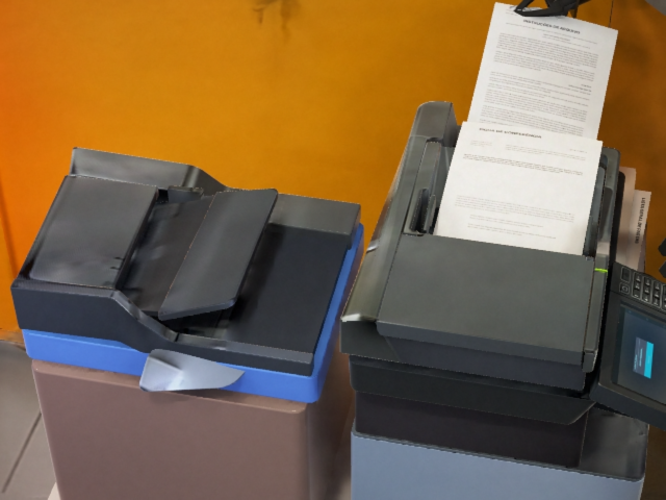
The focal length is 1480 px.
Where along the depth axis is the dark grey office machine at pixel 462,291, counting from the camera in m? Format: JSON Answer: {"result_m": 1.96}
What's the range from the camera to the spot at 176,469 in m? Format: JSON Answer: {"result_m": 2.26}
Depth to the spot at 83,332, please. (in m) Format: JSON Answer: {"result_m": 2.14}
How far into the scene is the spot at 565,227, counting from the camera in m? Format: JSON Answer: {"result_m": 2.09}
